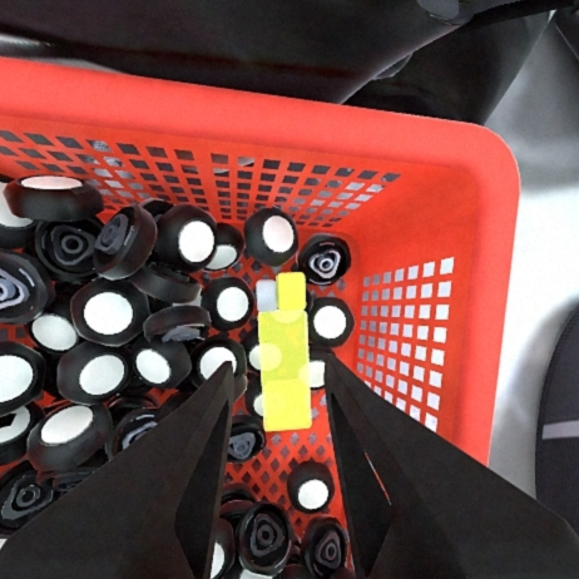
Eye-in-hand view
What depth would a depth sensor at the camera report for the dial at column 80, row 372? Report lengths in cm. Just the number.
11.4

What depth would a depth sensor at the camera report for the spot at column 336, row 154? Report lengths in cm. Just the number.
9.6

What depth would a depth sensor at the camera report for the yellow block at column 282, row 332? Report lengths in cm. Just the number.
13.6

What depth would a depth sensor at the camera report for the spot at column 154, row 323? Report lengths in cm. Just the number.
11.6

